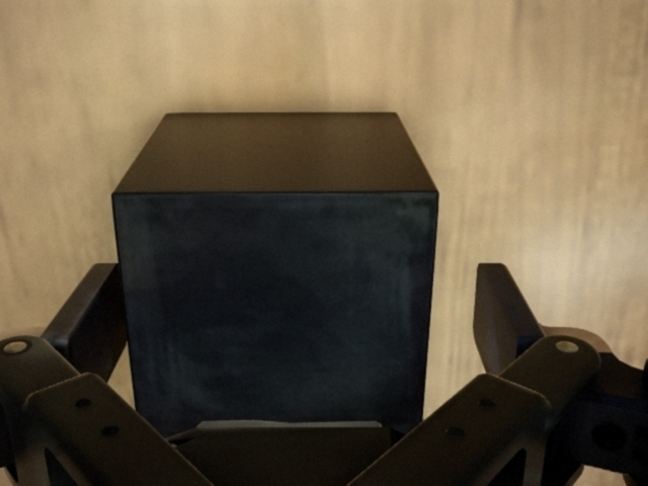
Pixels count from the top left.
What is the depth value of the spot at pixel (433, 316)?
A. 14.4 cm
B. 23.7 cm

B

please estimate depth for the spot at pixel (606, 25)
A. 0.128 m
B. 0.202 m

B

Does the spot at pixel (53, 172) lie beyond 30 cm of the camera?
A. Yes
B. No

B

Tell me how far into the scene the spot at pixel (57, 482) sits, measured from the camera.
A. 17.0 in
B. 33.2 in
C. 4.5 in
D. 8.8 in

C

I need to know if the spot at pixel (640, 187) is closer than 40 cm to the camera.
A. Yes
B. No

A

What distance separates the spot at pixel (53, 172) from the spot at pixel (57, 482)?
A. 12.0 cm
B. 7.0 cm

A

